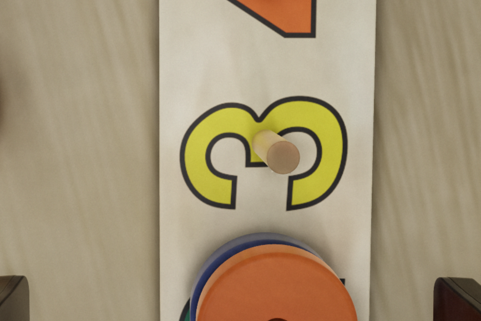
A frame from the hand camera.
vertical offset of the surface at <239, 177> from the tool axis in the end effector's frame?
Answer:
up 2.4 cm
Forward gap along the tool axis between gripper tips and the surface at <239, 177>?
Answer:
2.5 cm
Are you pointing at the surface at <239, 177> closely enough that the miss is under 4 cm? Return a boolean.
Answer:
true
